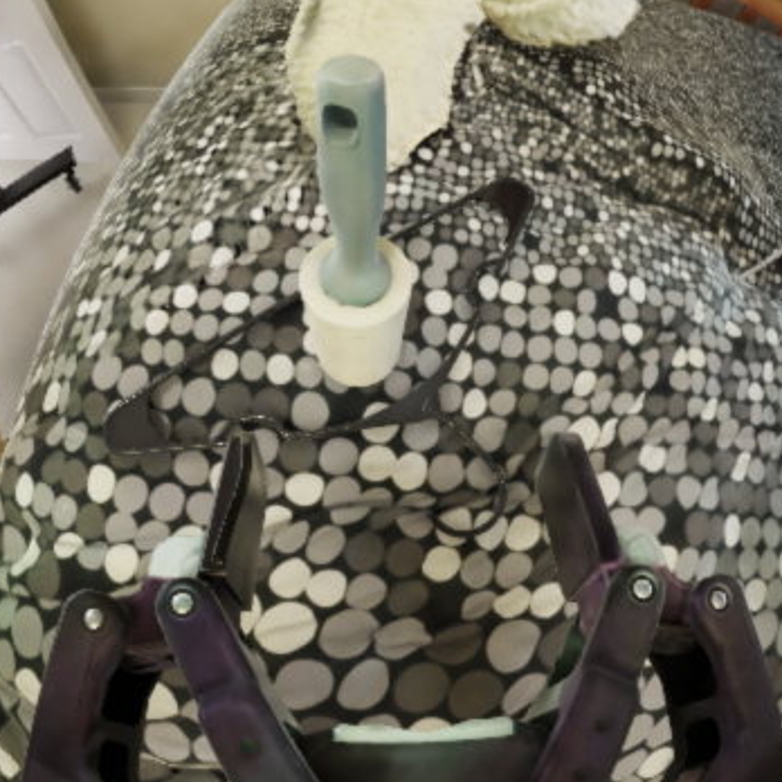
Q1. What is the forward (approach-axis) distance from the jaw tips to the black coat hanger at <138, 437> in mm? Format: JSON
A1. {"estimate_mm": 126}

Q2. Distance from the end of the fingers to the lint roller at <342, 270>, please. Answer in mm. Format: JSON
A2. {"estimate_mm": 134}

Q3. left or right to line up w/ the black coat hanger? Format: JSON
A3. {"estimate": "left"}

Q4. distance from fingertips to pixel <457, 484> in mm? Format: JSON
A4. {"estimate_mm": 241}

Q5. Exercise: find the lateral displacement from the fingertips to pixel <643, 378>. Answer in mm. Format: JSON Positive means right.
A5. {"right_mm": 223}

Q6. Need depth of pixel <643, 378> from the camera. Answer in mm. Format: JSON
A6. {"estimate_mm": 356}

